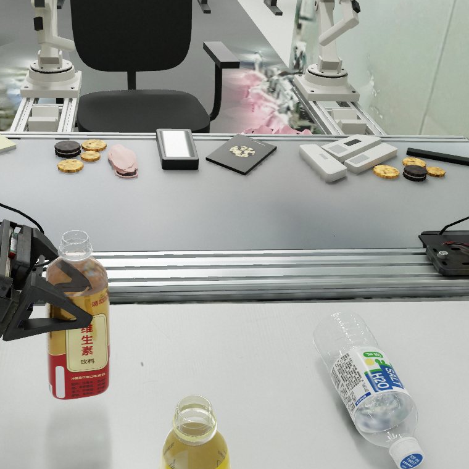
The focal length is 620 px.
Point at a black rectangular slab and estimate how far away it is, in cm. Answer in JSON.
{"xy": [178, 154], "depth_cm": 121.1}
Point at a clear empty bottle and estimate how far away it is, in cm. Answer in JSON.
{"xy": [352, 357], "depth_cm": 70.1}
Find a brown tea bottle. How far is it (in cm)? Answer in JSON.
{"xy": [70, 360], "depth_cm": 61.2}
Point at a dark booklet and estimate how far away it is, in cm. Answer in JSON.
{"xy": [232, 156], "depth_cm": 125.5}
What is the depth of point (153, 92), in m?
2.473
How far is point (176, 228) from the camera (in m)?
1.022
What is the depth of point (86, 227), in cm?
101.0
